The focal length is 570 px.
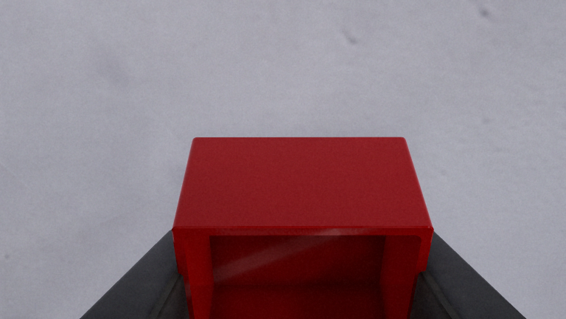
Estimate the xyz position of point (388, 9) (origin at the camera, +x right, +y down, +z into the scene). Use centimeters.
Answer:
(2.2, -3.1, 11.9)

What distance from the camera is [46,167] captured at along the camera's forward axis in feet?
0.463

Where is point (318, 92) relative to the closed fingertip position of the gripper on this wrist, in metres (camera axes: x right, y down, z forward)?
(0.006, -0.030, 0.038)

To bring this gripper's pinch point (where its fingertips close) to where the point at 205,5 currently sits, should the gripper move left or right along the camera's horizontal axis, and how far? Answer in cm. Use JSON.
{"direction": "left", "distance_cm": 1.8}

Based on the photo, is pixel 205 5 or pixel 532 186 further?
pixel 532 186

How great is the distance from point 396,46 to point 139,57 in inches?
2.18

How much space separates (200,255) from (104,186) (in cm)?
7.1

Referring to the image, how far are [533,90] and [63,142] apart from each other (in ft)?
0.364

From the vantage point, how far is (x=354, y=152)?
0.079 metres

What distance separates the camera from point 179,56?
0.123 metres

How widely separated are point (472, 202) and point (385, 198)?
92 mm

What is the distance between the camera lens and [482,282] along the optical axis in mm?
69

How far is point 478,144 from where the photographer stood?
0.142m

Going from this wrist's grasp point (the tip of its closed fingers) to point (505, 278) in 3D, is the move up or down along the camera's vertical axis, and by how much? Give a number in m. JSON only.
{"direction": "down", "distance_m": 0.021}

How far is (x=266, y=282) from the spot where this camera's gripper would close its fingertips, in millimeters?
10

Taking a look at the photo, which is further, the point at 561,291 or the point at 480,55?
the point at 561,291

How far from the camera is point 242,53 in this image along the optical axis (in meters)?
0.124

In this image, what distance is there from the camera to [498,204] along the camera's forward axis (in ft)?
0.511

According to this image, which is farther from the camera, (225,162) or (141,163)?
(141,163)

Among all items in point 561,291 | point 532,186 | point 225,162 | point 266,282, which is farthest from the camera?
point 561,291

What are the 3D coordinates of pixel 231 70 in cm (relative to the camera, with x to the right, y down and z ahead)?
(-1.1, -2.0, 12.6)

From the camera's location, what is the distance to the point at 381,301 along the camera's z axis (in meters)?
0.095

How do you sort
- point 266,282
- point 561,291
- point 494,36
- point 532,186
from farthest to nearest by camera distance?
point 561,291
point 532,186
point 494,36
point 266,282

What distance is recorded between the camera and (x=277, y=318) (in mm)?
93

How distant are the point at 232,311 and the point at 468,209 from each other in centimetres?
8.6

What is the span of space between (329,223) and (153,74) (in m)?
0.072

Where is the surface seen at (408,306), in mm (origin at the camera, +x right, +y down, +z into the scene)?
(17, 19, 76)
